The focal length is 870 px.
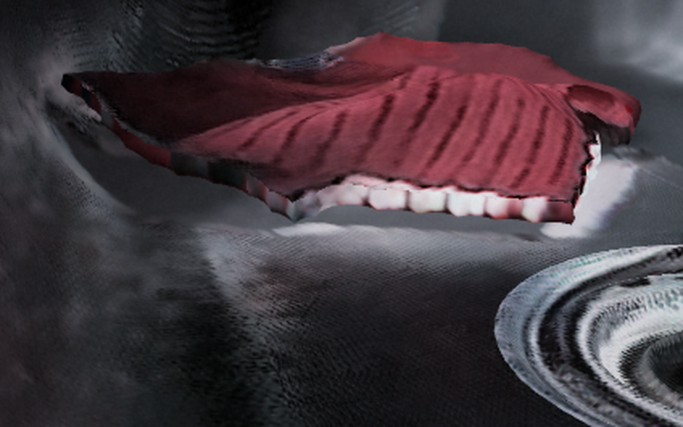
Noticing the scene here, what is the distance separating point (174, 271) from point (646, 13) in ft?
0.828

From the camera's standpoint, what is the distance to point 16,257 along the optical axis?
0.549 feet

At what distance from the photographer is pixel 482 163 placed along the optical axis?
9.88 inches

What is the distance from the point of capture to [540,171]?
249mm

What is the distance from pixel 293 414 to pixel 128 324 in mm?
46

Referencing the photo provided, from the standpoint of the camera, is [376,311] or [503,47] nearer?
[376,311]

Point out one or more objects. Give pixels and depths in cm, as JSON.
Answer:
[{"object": "pink cloth", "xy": [405, 144], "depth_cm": 25.7}]

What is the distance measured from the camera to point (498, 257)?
22.8 centimetres

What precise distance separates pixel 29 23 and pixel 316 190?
4.34 inches

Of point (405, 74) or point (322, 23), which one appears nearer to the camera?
point (405, 74)

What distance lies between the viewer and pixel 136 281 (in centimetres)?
20.4

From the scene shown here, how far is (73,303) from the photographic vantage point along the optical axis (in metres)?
0.173

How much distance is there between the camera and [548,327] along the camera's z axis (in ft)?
0.644

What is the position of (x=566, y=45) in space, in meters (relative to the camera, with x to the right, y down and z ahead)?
(0.098, -0.073, 0.375)

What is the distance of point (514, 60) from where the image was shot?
13.11 inches

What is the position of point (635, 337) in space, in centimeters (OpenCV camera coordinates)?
(6.8, 2.9, 20.1)

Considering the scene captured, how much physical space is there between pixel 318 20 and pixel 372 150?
0.114 m

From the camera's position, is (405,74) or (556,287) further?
(405,74)
